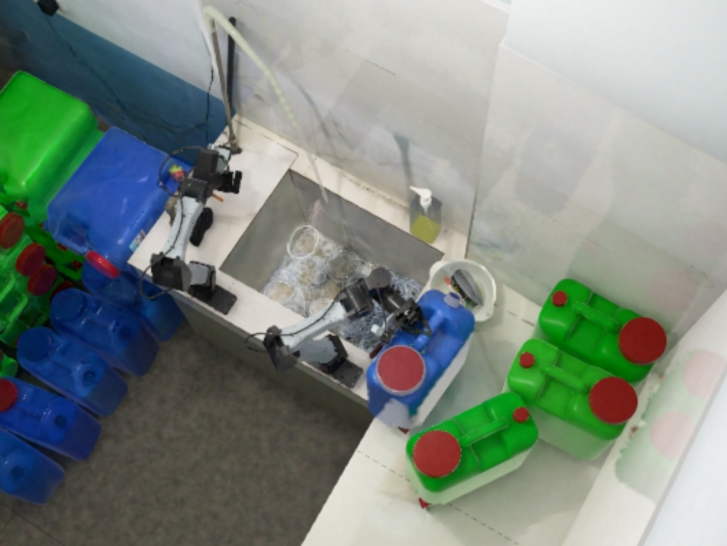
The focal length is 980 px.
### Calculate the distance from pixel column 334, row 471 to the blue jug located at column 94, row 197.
Around 1.39 m.

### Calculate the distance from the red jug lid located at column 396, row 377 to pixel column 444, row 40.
Around 0.85 m.

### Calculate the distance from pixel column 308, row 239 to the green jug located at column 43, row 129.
Around 0.99 m.

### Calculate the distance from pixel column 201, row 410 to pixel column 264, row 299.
Around 0.97 m.

